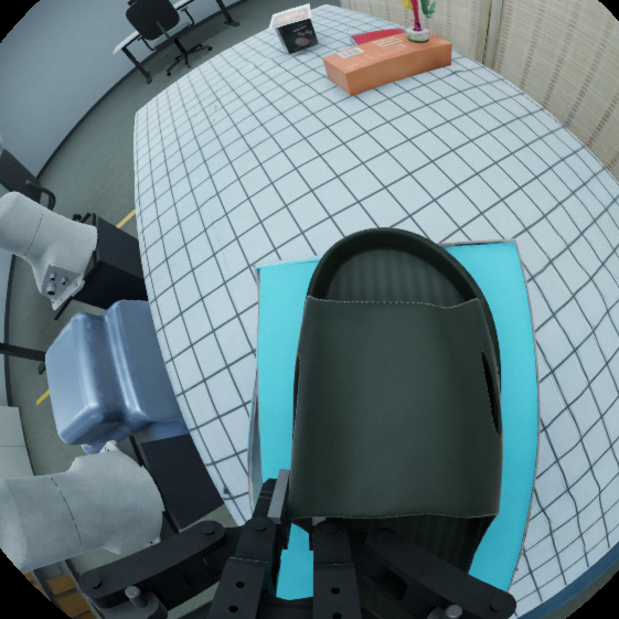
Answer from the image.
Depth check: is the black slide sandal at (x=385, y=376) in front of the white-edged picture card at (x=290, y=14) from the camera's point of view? Yes
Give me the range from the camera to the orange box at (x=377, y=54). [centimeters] 30.0
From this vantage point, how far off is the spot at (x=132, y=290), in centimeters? 57.9
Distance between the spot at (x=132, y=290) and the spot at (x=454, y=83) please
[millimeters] 782
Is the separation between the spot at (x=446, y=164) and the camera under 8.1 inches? No
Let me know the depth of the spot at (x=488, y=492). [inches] 3.1
